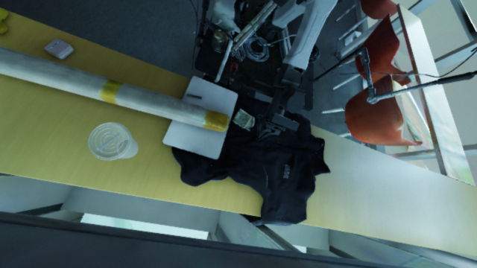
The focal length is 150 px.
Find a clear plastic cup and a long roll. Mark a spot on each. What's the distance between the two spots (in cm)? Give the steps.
Clear plastic cup: at (113, 132), depth ≈ 37.1 cm
Long roll: at (37, 65), depth ≈ 40.1 cm
Gap in the image plane ≈ 29.7 cm
Depth gap = 40.1 − 37.1 = 3.0 cm
Total distance = √(gap in the image plane² + depth gap²) = √(29.7² + 3.0²) = 29.9 cm
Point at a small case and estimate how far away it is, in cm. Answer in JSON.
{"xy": [59, 46], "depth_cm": 47.2}
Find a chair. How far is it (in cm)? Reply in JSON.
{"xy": [374, 120], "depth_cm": 123.6}
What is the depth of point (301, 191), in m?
0.581
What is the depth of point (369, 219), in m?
0.701
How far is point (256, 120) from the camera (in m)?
0.641
